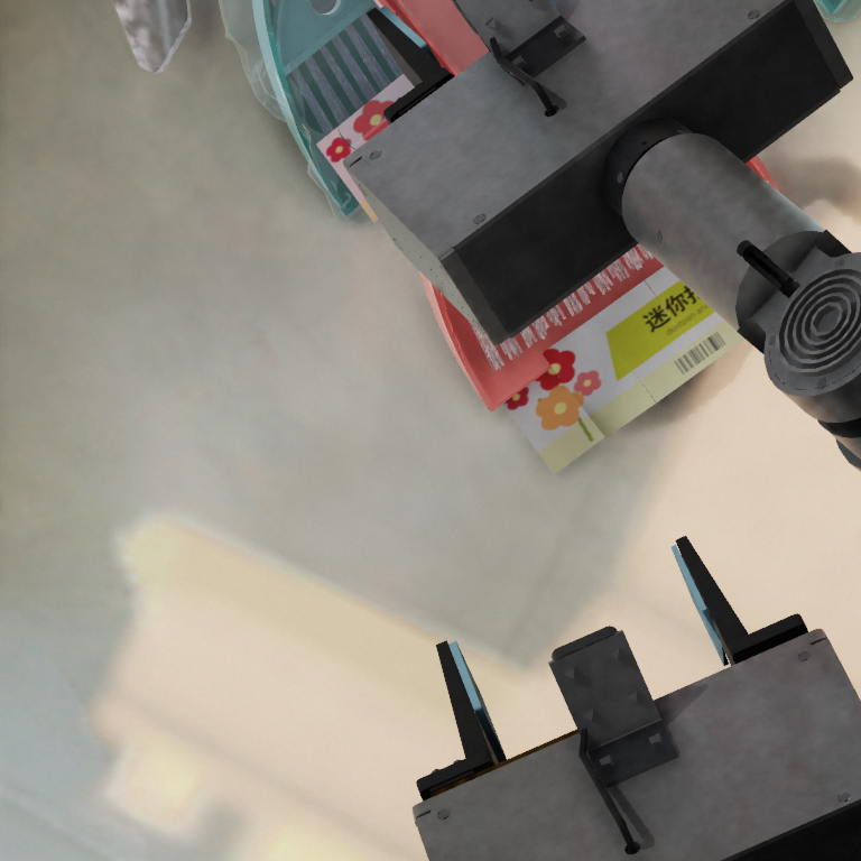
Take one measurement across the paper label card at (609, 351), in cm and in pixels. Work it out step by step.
Physical size ≈ 4.0 cm
Edge pixels: (587, 321), (649, 407)
Size in pixels = √((649 - 587)² + (407 - 321)²) = 106 px
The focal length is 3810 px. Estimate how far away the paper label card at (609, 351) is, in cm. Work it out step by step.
Depth = focal length × physical size / size in pixels = 3810 × 4.0 / 106 = 143.8 cm
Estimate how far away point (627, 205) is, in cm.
123.2
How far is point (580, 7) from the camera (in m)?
1.30
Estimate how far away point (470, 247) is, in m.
1.24
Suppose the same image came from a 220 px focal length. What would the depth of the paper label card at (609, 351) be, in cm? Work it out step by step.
Depth = focal length × physical size / size in pixels = 220 × 4.0 / 106 = 8.3 cm
